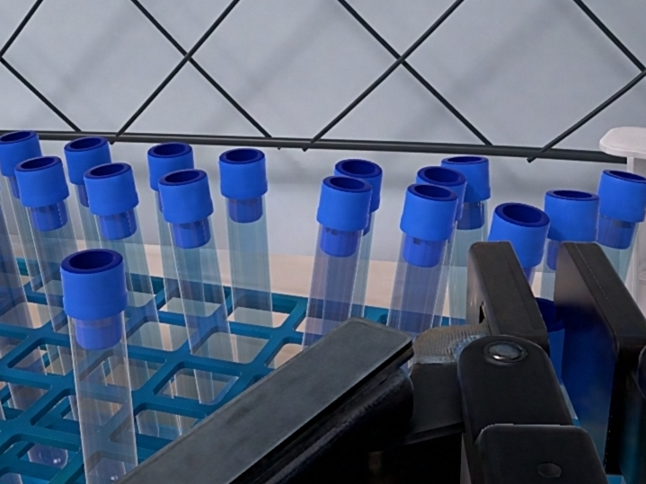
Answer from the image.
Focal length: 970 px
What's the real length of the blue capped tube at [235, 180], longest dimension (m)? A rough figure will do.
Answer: 0.05 meters
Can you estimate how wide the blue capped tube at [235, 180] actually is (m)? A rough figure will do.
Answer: 0.01 meters
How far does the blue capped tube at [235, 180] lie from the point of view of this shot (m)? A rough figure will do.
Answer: 0.27 meters
